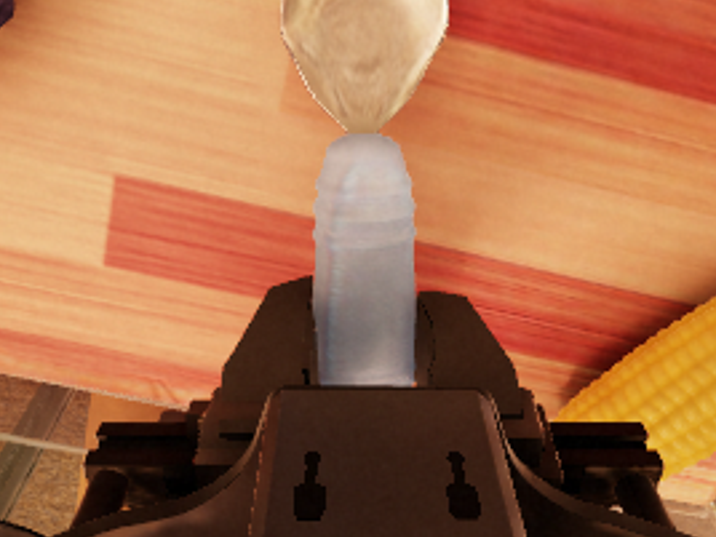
<question>The spot at <613, 452> — depth?</question>
<answer>I'd say 120 millimeters.</answer>
<question>Ranking the spot at <418, 76> and the spot at <172, 172> by distance from the camera, which comes out farther?</question>
<answer>the spot at <172, 172></answer>
<question>Compare the depth of the spot at <46, 78> and the spot at <340, 231>; which is closer to the camera?</question>
<answer>The spot at <340, 231> is closest.</answer>
